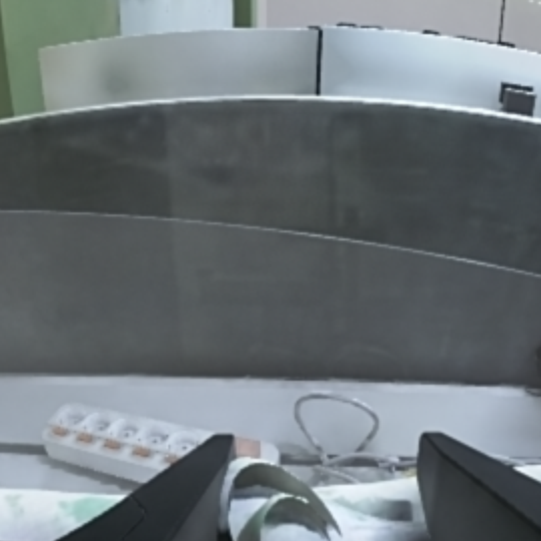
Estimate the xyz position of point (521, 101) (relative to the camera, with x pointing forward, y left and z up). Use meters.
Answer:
(0.844, -0.414, 0.310)

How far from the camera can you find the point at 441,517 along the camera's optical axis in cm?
8.6

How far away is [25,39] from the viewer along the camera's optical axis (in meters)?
1.462

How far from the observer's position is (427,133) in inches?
24.54

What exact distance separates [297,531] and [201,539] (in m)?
0.024

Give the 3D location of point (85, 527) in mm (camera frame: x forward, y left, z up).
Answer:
(60, 24, -31)

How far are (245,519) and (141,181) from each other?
0.628 metres

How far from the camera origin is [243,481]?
3.85 inches

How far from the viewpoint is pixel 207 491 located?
0.075 m

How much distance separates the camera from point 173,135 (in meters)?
0.645

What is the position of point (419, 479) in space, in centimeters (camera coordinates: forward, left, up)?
(10.1, -3.0, -4.1)

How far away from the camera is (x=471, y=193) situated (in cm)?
65.3

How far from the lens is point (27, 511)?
0.339 ft

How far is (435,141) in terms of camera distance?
62.7 centimetres
